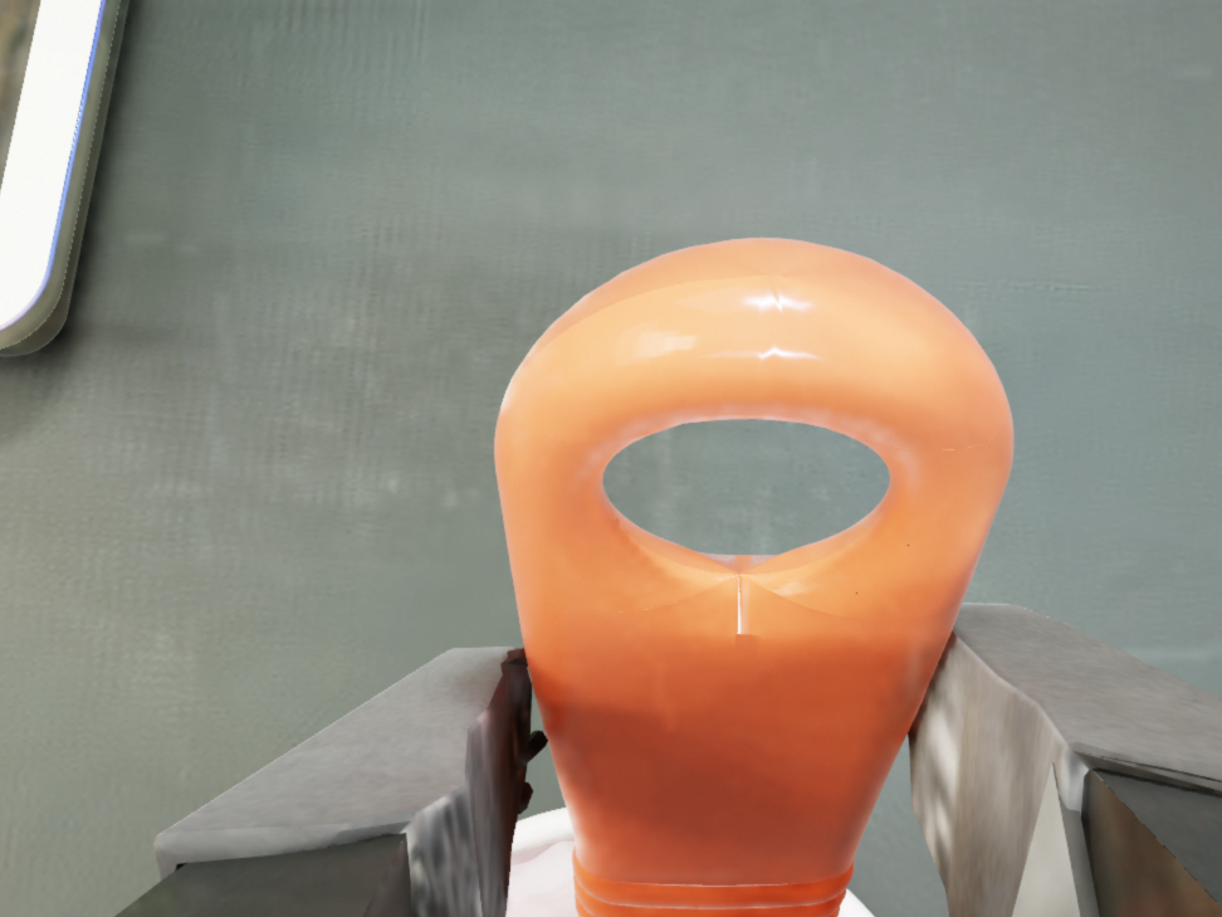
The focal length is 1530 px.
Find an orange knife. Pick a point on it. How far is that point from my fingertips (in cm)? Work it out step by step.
Where the fingertips would meet: at (724, 688), depth ≈ 10.2 cm
Orange knife: at (748, 746), depth ≈ 9.7 cm
Forward = object depth - fingertip depth = 9.7 - 10.2 = -0.5 cm
Right of the fingertips ≈ 0.1 cm
Down from the fingertips ≈ 0.3 cm
Total distance = sqrt(forward^2 + right^2 + down^2) = sqrt((-0.5)^2 + 0.1^2 + 0.3^2) = 0.6 cm
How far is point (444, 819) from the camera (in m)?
0.074
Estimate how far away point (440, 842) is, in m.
0.074
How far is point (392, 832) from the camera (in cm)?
7.2
